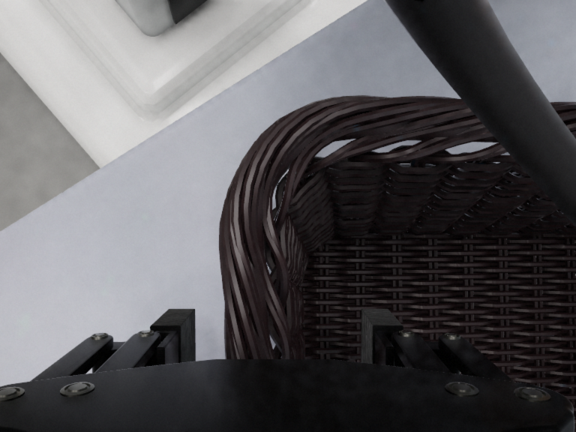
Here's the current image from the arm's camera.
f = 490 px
Measured from the camera, point column 58, row 296 is 9 inches away.
Seen from the camera, point column 548, row 19 lies at a depth of 10 inches.
The photo places point column 232, row 52 at a depth of 27 inches.
The range from the camera to point column 492, row 187 is 7 inches.
Between point column 222, row 238 and point column 34, row 29, the object deeper in the scene is point column 34, row 29.
The direct distance between point column 492, row 187 and point column 58, row 296 works out to 8 inches.
From the viewpoint of this photo, point column 410, row 107 is 6 inches away.
